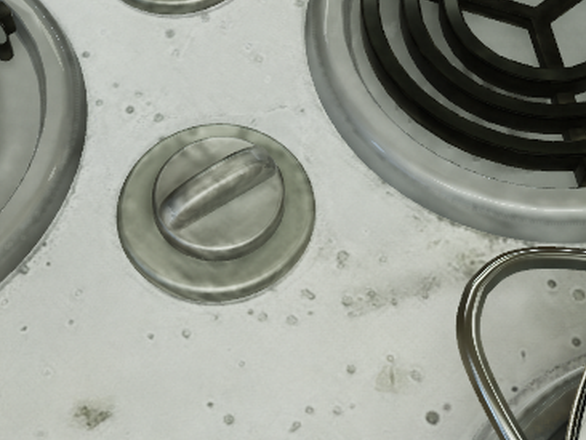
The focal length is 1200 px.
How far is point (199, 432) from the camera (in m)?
0.294
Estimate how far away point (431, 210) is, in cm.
32.7
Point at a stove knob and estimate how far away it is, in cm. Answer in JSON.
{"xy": [223, 183], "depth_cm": 31.0}
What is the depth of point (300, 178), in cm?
32.9
